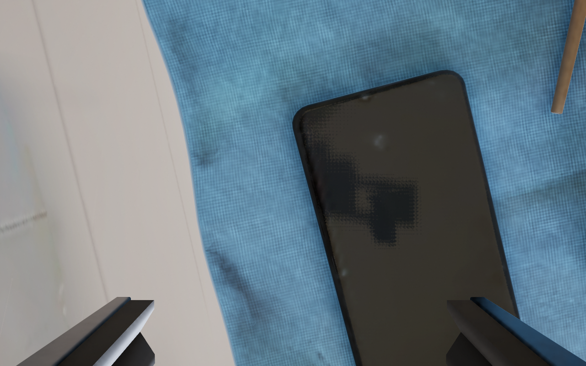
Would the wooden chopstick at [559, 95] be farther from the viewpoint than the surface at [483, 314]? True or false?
True
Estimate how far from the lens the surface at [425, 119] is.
25.7 centimetres
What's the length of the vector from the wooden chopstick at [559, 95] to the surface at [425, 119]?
6.3 centimetres
